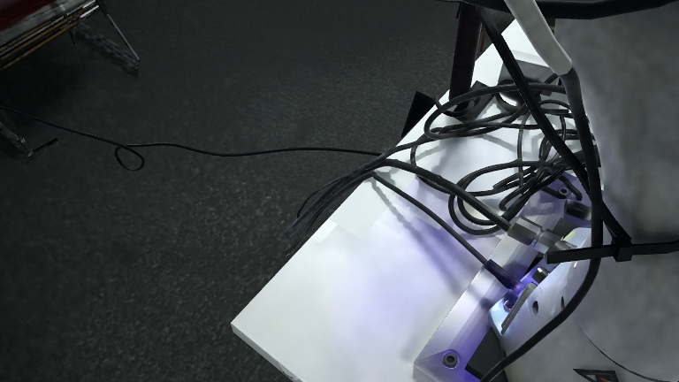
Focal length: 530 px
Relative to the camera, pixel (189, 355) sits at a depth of 1.30 m.
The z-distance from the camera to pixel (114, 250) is 1.49 m.
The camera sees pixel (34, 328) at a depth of 1.36 m.
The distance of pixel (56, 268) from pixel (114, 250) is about 0.16 m.
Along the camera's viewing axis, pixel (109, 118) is 1.82 m out.
